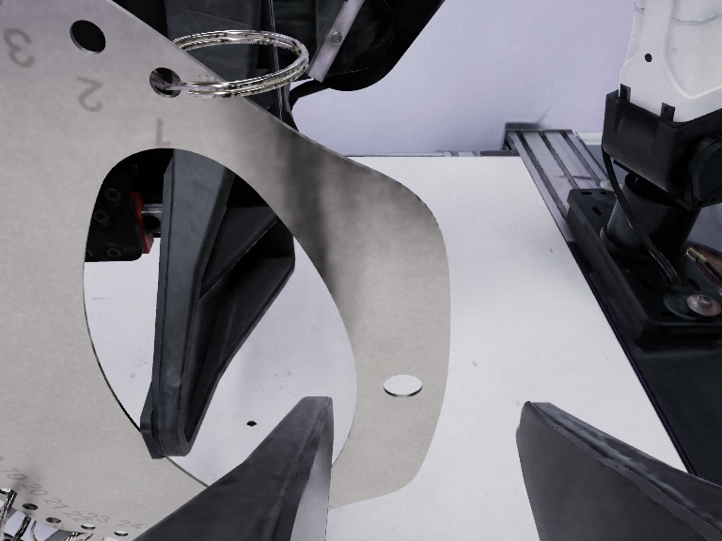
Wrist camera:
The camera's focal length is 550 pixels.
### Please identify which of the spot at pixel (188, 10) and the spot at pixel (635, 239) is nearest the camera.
spot at pixel (188, 10)

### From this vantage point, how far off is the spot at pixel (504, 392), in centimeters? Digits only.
39.3

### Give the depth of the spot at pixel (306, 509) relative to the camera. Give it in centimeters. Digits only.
6.9

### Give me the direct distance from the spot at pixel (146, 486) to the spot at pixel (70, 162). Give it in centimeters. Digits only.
10.0

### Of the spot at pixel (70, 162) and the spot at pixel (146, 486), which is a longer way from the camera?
spot at pixel (146, 486)

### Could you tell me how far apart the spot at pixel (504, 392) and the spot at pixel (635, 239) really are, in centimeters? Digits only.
17.9

